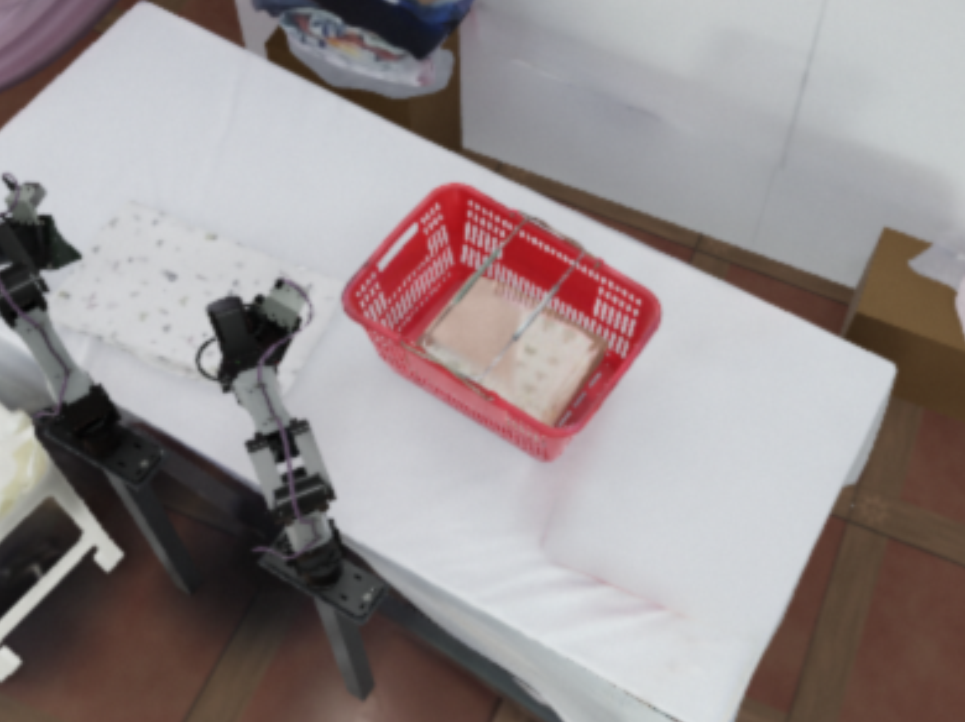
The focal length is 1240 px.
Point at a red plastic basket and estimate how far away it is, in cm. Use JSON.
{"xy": [409, 255], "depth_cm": 225.7}
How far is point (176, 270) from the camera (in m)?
2.36
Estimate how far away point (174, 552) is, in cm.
258.3
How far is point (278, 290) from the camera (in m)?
2.02
